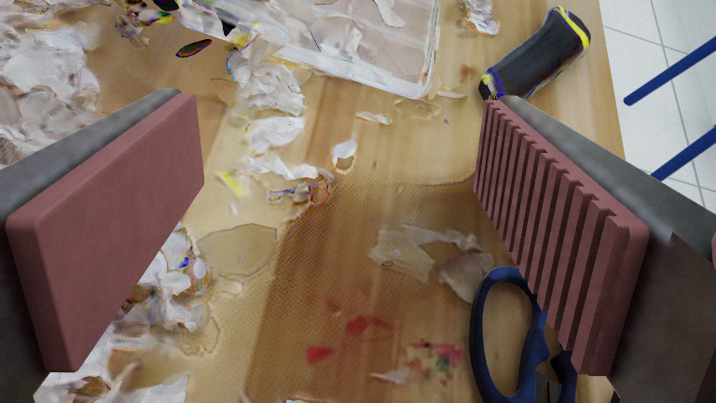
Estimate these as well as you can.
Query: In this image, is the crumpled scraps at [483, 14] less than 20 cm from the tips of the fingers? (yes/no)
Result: No
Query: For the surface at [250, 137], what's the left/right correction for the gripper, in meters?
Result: Left: 0.051 m
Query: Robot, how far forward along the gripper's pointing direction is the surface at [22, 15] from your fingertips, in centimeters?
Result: Roughly 18.9 cm
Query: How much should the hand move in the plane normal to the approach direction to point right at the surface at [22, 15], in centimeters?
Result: Left: 17.3 cm; up: 1.1 cm
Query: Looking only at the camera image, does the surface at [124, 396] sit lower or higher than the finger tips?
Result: Lower
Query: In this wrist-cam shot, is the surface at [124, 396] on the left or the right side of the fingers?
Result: Left
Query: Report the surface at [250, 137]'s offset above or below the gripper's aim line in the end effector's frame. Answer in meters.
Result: Down: 0.049 m
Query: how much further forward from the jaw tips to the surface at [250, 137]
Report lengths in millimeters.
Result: Roughly 159 mm
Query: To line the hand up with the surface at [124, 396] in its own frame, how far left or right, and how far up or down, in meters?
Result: Left: 0.086 m; down: 0.118 m
